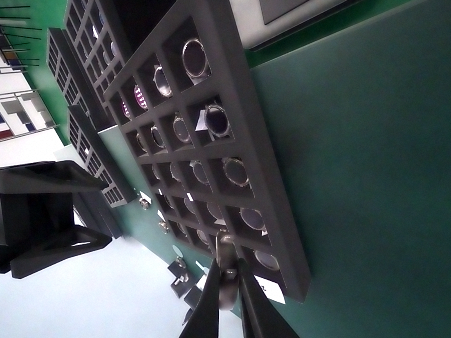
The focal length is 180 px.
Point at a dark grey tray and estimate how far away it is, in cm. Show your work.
Position in the image: (82, 130)
Opposite edges: (67, 110), (125, 204)
Apparent span = √((125 - 67)² + (204 - 110)²) = 110 px
Physical span ≈ 37.2 cm
Depth = focal length × physical span / apparent span = 180 × 37.2 / 110 = 60.9 cm
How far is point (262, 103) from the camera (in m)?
0.192
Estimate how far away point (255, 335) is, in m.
0.065
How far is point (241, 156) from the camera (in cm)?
19.5
